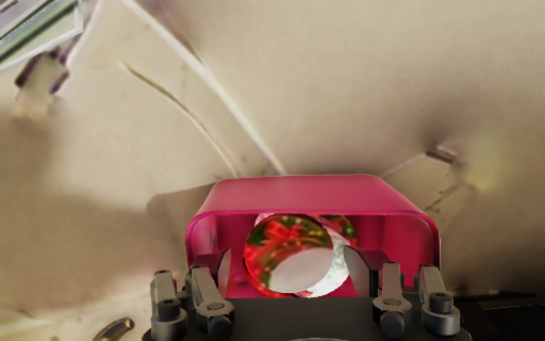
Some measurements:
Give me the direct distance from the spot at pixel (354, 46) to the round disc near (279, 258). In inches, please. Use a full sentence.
From the spot at pixel (354, 46) to the round disc near (279, 258) it is 5 inches.

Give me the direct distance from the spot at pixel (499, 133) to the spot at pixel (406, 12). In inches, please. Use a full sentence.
From the spot at pixel (499, 133) to the spot at pixel (406, 12) it is 4 inches.

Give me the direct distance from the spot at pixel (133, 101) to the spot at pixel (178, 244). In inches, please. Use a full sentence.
From the spot at pixel (133, 101) to the spot at pixel (178, 244) it is 4 inches.

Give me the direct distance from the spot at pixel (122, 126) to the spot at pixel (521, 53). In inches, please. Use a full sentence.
From the spot at pixel (122, 126) to the spot at pixel (521, 53) it is 9 inches.

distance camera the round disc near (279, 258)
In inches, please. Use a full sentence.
The round disc near (279, 258) sits 10 inches from the camera.

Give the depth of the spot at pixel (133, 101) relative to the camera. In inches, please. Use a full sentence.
The distance between the camera and the spot at pixel (133, 101) comes out to 10 inches.

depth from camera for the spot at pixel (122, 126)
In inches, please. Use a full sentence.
The distance between the lens and the spot at pixel (122, 126) is 10 inches.

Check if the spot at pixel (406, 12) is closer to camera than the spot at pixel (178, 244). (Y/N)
Y

